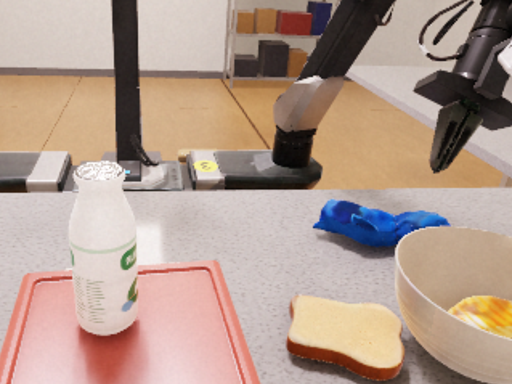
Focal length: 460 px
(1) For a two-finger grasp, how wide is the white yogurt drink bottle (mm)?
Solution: 49 mm
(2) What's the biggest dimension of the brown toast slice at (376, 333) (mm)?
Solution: 113 mm
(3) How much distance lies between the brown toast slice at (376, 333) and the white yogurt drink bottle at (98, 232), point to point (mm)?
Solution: 311 mm
